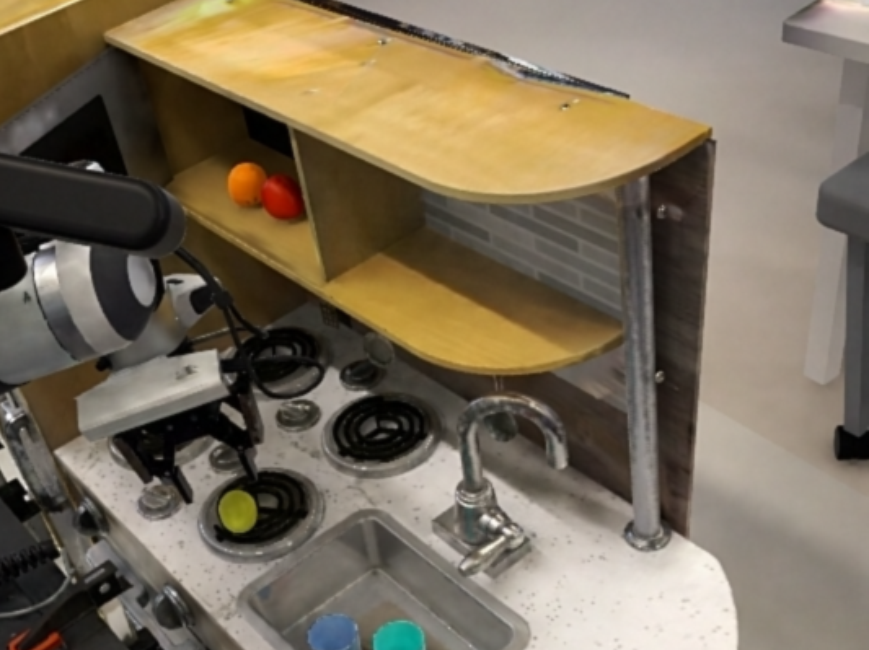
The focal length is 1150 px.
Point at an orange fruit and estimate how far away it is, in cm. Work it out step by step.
Pixel: (248, 180)
Edge pixels: (247, 163), (247, 205)
Span in the image = 205 - 163 = 42 px
Real span ~ 4.2 cm
Distance from the camera = focal length * real span / span in the image = 1150 * 4.2 / 42 = 115.0 cm
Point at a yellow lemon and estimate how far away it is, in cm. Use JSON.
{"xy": [235, 509], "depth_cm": 116.0}
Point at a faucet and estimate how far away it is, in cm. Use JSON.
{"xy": [480, 406], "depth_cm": 100.3}
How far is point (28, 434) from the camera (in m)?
1.41
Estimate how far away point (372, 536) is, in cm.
120.1
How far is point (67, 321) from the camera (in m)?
0.88
